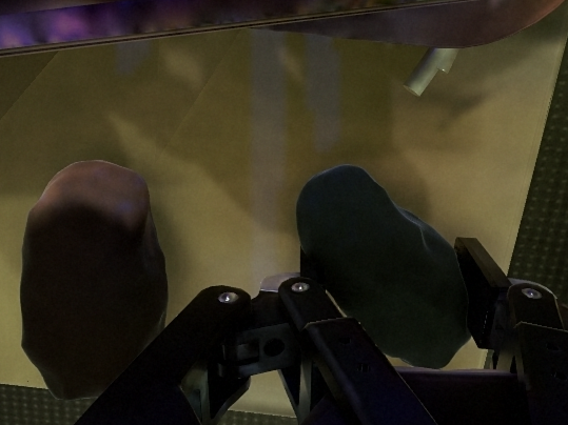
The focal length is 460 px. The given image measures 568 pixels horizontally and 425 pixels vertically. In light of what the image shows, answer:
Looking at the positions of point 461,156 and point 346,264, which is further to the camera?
point 461,156

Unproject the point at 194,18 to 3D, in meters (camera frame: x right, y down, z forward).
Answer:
(-0.024, -0.053, 0.131)

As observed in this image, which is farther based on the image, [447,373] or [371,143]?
[371,143]

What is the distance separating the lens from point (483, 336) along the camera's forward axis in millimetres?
132

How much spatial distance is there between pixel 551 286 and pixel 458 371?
1.034 metres

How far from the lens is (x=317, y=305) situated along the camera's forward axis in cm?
11.2

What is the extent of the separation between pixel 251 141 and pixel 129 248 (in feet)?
0.197

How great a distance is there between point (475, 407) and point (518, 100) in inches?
4.77

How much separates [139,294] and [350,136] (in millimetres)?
92

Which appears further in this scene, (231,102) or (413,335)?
(231,102)

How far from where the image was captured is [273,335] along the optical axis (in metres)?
0.116

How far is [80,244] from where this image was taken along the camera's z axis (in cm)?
13.7

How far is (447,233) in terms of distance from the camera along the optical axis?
0.177 meters

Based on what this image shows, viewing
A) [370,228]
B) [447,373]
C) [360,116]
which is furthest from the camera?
[360,116]

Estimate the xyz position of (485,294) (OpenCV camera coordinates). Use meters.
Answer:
(0.058, 0.023, 0.130)

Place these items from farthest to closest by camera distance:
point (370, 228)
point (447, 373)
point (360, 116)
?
1. point (360, 116)
2. point (370, 228)
3. point (447, 373)

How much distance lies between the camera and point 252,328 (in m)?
0.113

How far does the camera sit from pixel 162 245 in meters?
0.185

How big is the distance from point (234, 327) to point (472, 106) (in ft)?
0.384

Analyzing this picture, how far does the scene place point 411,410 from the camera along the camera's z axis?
0.243 ft

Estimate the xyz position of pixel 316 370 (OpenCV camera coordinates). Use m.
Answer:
(0.007, 0.034, 0.097)

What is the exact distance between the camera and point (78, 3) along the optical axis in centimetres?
13.9
